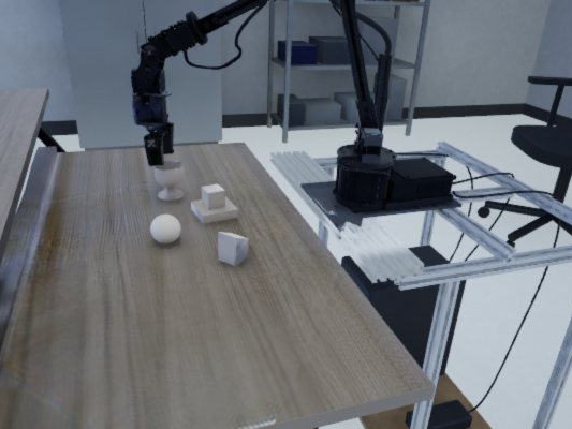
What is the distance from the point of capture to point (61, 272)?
643mm

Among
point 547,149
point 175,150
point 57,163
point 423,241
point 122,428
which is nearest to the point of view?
point 122,428

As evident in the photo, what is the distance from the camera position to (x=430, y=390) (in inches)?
19.26

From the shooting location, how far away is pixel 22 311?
569mm

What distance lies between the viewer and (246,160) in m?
1.056

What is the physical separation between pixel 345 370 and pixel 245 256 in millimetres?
239

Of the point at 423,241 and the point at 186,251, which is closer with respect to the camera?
the point at 186,251

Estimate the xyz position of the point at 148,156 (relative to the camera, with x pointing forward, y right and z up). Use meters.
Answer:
(0.782, -0.215, 0.092)

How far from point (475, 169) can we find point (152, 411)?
88.3cm

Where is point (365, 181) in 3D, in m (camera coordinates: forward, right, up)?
(0.797, 0.128, 0.053)

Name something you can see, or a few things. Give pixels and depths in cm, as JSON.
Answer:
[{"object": "flat block", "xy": [203, 216], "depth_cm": 77.4}, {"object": "ball", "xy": [163, 228], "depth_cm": 69.7}, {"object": "cup", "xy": [171, 174], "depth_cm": 83.1}]

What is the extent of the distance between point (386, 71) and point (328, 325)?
653mm

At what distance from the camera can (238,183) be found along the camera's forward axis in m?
0.937

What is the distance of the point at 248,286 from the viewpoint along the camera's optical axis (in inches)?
24.82

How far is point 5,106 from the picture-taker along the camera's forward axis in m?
0.853

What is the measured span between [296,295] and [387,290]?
1.675ft

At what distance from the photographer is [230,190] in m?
0.907

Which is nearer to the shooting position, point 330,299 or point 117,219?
point 330,299
